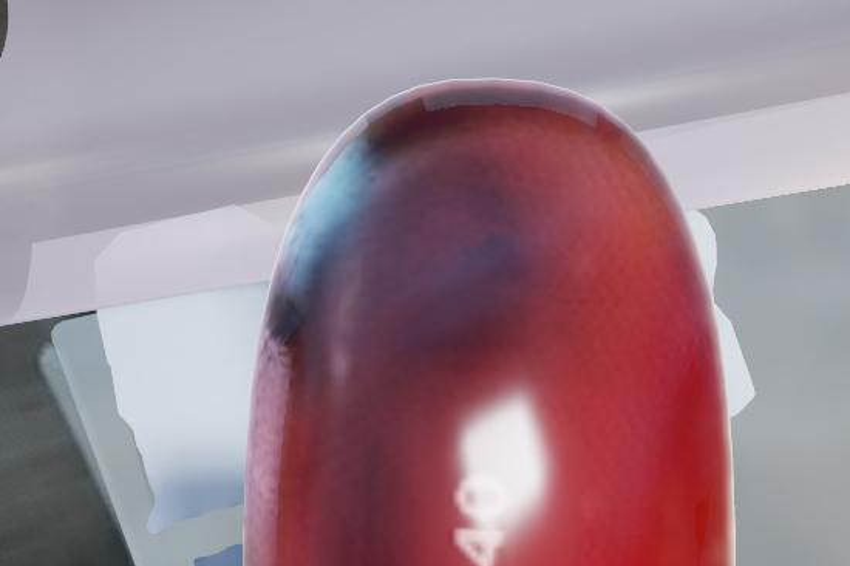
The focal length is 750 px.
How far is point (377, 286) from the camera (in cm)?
9.0
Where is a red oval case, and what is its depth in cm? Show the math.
Pixel: (533, 464)
Endpoints: (250, 409), (729, 409)
Apparent size = 729 - 250 = 479 px
Actual size ≈ 6.2 cm
Depth = focal length · actual size / apparent size = 750 · 6.2 / 479 = 9.7 cm
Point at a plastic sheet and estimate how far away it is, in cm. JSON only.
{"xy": [84, 375], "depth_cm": 18.1}
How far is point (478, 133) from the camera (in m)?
0.094
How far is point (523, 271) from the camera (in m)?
0.090
